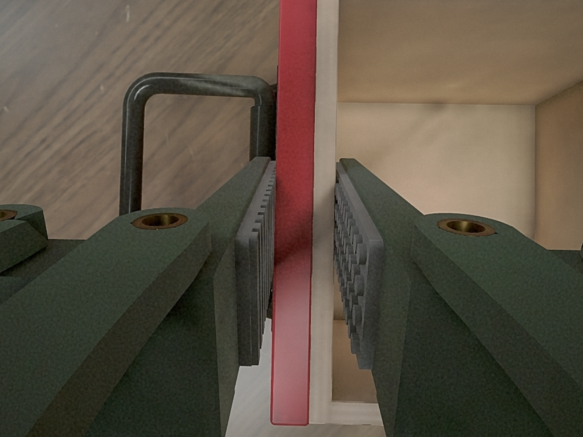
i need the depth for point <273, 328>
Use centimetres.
9.7 centimetres
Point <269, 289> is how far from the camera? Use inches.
3.2 inches
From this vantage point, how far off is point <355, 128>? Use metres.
0.186 metres
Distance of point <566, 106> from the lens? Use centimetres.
16.2 centimetres
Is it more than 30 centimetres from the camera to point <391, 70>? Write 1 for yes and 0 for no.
0
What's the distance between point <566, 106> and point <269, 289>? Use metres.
0.155 metres
